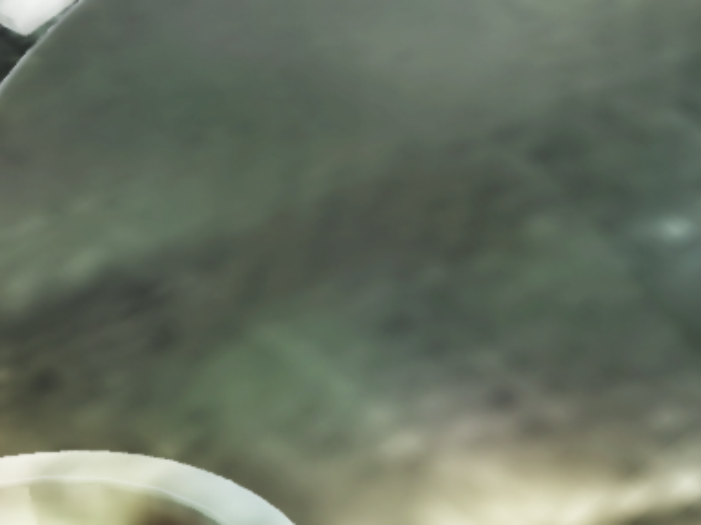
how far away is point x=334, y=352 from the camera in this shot 37.5 cm
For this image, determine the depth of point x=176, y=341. 38.2 cm
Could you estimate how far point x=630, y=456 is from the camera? 35.6 cm
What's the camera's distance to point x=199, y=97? 42.7 cm
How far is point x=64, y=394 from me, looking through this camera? 37.8 cm
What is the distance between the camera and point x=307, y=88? 42.3 cm
